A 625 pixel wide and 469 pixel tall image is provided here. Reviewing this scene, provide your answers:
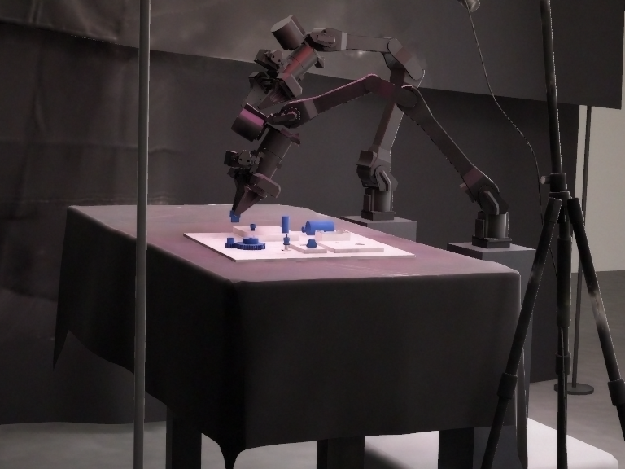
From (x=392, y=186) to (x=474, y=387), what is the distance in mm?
902

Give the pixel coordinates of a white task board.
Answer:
(274,237)

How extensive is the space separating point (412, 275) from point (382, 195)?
0.876 metres

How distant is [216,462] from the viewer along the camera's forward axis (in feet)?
13.208

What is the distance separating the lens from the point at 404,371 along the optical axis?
267.9 centimetres

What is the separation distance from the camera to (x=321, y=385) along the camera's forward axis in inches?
103.08

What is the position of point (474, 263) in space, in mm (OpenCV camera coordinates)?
(323, 58, 2865)

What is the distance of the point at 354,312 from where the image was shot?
8.646 feet

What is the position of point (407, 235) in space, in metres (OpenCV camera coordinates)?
(0.235, 0.003, 3.545)

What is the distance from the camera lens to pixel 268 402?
257.2cm

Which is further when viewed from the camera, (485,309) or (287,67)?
(287,67)

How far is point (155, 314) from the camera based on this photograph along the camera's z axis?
2921 mm

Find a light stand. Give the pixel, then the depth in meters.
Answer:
(563, 208), 2.738 meters

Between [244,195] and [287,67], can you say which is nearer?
[244,195]

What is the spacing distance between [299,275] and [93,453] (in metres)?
1.640

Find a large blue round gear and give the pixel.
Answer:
(247, 245)

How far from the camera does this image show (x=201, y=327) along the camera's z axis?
267.6cm

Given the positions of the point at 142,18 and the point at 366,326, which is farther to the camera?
the point at 366,326

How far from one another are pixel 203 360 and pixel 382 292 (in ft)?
1.166

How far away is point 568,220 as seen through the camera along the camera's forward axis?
277.4 centimetres
